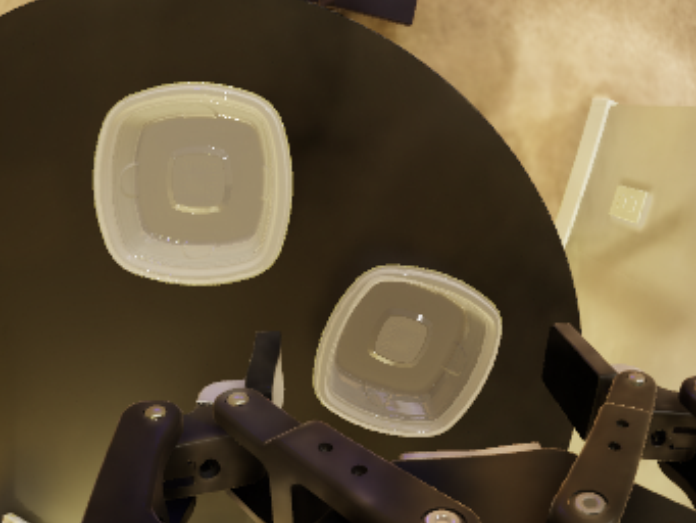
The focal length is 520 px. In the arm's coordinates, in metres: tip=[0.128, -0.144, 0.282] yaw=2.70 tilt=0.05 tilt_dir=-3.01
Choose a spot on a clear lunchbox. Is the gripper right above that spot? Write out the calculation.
Clear lunchbox: pixel (141, 146)
Going straight down, the gripper lands at: (336, 196)
Offset right in the picture ~ -0.186 m
Offset up in the picture ~ 0.057 m
Picture right, in the arm's axes = (cos(yaw), sin(yaw)) = (cos(2.70), sin(2.70)) = (-0.904, 0.427)
Picture up, in the arm's axes = (-sin(yaw), cos(yaw)) = (-0.427, -0.904)
Move = offset right * picture right + offset up * picture up = -0.186 * (-0.904, 0.427) + 0.057 * (-0.427, -0.904) = (0.144, -0.131) m
Target = tip + move = (0.128, -0.144) + (0.144, -0.131) = (0.272, -0.275) m
Distance to move = sqrt(0.144**2 + (-0.131)**2) = 0.195 m
Lined up (within 0.02 m)? 0.195 >= 0.02, so no
